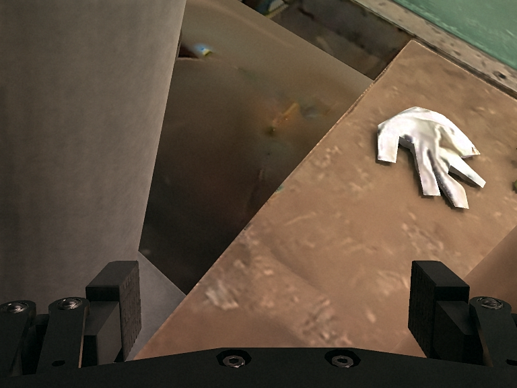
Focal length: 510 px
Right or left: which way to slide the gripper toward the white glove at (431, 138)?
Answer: The white glove at (431, 138) lies to the gripper's right.
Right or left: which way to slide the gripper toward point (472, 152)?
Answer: Point (472, 152) lies to the gripper's right.
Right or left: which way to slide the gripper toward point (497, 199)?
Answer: Point (497, 199) lies to the gripper's right.
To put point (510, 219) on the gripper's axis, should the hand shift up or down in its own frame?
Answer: In the gripper's own frame, pointing straight at point (510, 219) requires the gripper to move down.
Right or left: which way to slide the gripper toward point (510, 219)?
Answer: Point (510, 219) lies to the gripper's right.
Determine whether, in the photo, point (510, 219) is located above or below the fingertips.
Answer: In the photo, point (510, 219) is above the fingertips.
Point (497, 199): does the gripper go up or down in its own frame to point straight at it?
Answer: For pointing at point (497, 199), the required vertical shift in gripper coordinates is down.
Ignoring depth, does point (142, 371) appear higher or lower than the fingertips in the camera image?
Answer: In the camera image, point (142, 371) appears lower than the fingertips.
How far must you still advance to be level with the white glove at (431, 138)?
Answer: In the gripper's forward direction, the gap from the tips to the white glove at (431, 138) measures 32.8 centimetres.
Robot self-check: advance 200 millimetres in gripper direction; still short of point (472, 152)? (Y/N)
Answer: Y
